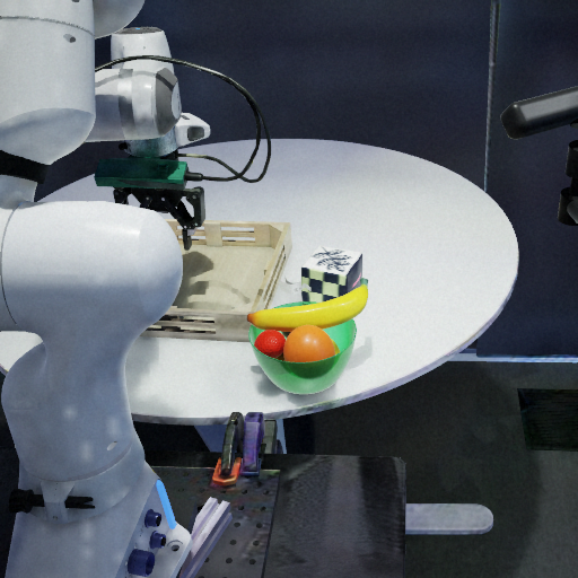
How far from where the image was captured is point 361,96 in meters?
2.134

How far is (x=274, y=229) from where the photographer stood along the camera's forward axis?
5.118 ft

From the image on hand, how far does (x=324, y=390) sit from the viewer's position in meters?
1.243

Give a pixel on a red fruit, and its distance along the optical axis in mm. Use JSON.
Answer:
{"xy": [269, 338], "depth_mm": 1195}

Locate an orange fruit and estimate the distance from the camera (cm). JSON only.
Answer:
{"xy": [309, 341], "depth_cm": 116.9}

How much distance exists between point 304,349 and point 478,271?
45.3 cm

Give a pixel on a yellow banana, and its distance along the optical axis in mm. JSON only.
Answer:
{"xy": [332, 314], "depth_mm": 1212}

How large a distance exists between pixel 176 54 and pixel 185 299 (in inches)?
35.17

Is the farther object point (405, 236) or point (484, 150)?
point (484, 150)

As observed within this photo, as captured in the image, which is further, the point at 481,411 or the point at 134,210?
the point at 481,411

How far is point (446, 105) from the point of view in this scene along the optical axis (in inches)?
83.57

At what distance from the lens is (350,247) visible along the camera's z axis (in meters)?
1.586

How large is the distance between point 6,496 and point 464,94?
1.480 metres

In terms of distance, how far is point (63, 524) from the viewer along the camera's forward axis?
799mm

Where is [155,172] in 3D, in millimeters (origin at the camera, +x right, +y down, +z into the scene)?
(-190, -166, 1245)

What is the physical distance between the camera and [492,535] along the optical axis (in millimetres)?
1948

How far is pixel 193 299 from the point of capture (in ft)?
4.797

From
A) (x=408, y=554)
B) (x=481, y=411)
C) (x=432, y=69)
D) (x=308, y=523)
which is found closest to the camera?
(x=308, y=523)

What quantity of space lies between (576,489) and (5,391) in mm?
1616

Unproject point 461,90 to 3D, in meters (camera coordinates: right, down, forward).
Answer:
(0.413, -0.476, 2.099)
